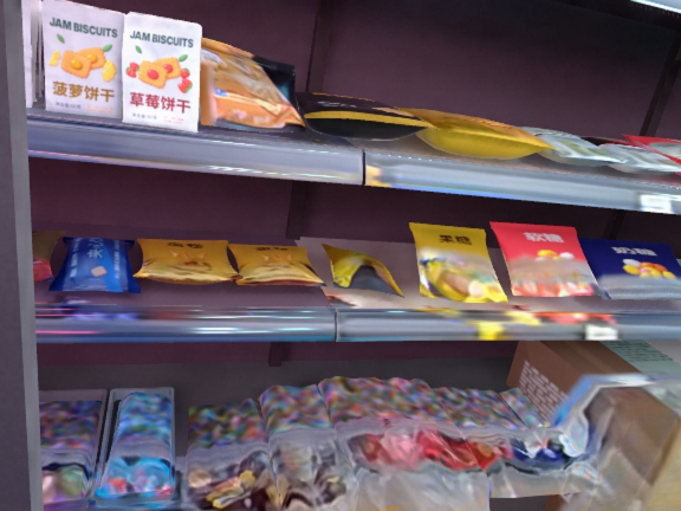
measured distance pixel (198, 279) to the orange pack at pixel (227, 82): 0.316 metres
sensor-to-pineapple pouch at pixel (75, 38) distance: 0.695 metres
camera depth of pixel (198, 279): 0.876 metres
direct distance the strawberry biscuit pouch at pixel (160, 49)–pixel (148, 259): 0.351 metres
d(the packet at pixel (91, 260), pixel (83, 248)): 0.030 metres
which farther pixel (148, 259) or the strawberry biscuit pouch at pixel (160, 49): Pixel (148, 259)
